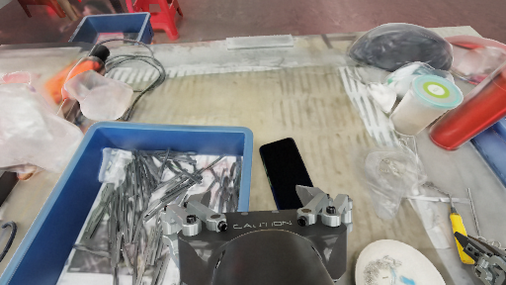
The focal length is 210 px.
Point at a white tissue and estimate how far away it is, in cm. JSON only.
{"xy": [374, 89], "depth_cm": 50.1}
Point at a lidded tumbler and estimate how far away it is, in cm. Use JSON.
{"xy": [411, 115], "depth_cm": 41.4}
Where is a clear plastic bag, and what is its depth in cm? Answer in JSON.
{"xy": [379, 187], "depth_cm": 36.4}
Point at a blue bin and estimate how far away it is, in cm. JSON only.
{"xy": [43, 253], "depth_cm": 28.5}
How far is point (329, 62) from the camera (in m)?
0.59
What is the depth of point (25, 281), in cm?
26.4
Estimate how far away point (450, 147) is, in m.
0.44
